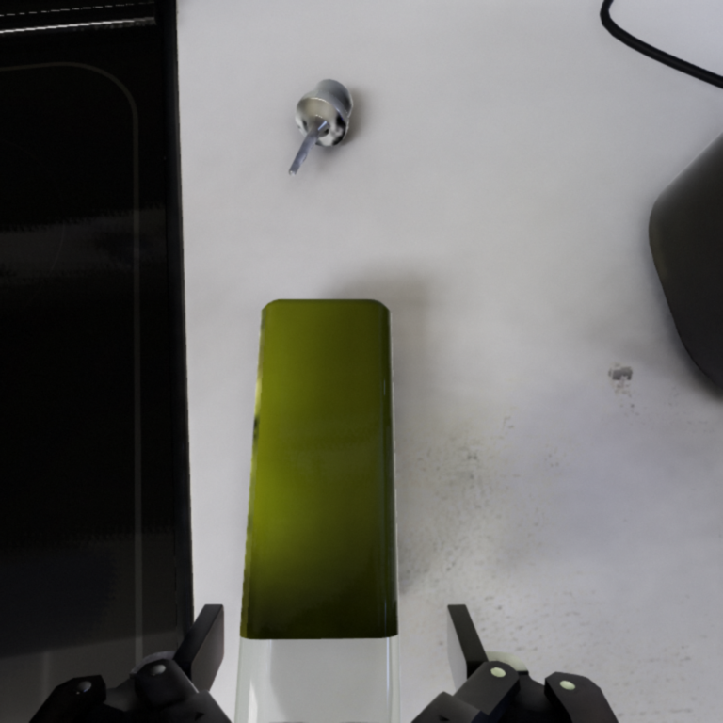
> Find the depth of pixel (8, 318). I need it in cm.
25.7 cm
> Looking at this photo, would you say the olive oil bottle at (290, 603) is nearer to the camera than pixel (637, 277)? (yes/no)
Yes
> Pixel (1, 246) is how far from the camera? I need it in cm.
27.0 cm
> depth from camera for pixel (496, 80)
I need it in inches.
12.3 in
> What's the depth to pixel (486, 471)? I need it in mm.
235 mm
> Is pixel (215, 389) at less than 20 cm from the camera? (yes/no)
No
